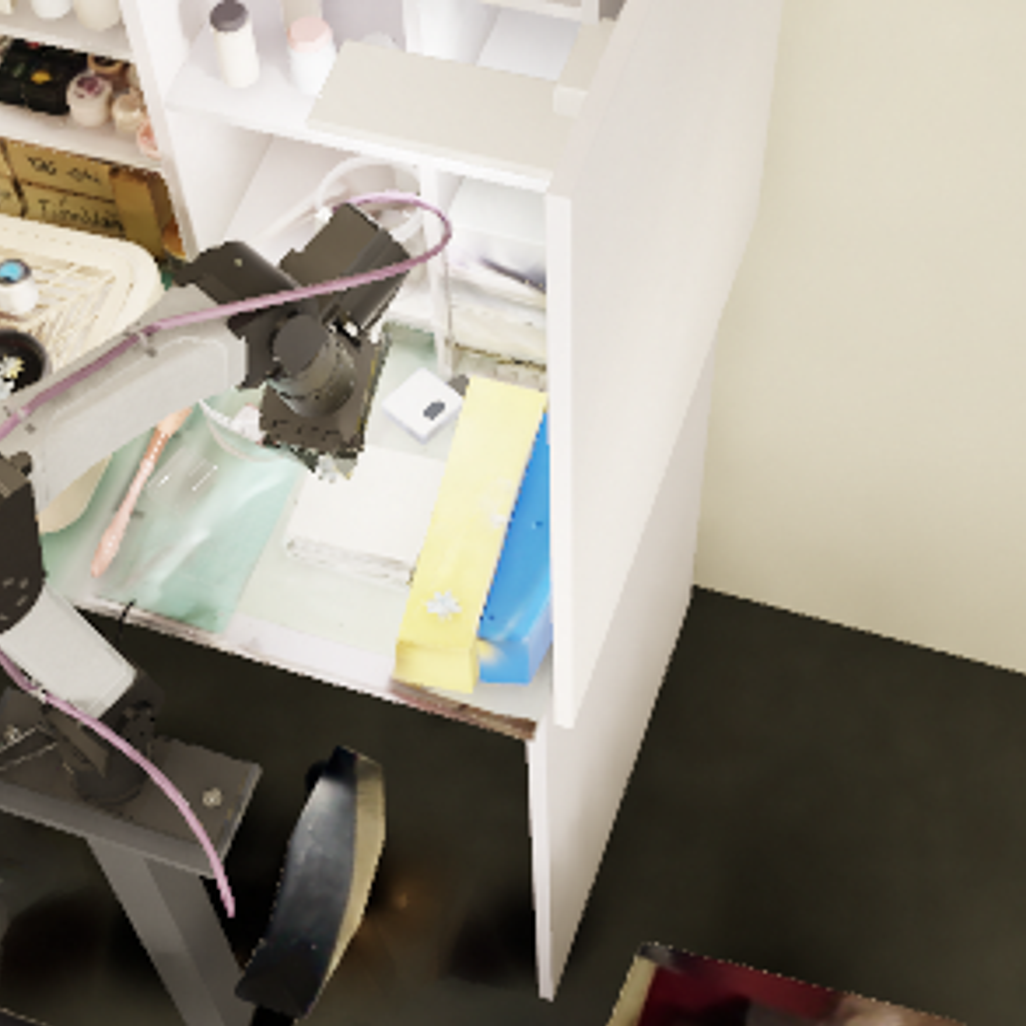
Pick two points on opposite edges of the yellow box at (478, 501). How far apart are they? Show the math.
Physical span ≈ 26.1 cm
Endpoints: (429, 686), (509, 385)
Apparent span = √((509 - 429)² + (686 - 385)²) = 311 px
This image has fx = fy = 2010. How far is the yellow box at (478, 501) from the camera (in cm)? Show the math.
Distance from the camera = focal length × physical span / apparent span = 2010 × 26.1 / 311 = 168.7 cm
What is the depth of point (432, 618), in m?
1.567
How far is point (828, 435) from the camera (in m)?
2.108
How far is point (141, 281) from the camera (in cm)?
175.3
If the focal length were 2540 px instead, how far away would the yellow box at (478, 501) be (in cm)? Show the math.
Distance from the camera = focal length × physical span / apparent span = 2540 × 26.1 / 311 = 213.2 cm
